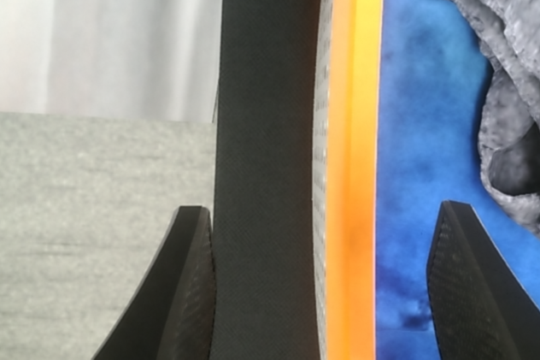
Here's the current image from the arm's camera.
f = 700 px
[request] Test item: indicate whether the surface at 432,220 is located left or right of the gripper.
[reply] right
[request] Want to know: the grey plastic laundry basket at 337,283 or the surface at 483,25, nearer the gripper tips?
[reply] grey plastic laundry basket at 337,283
[request] Looking at this frame, how far are the fingertips from the surface at 258,156? Give it in millimetres. Just the number.
[reply] 210
[request] From the tips of the fingers, how far forward along the approach axis is the surface at 432,220? Give it in millimetres. Just the number.
[reply] 87
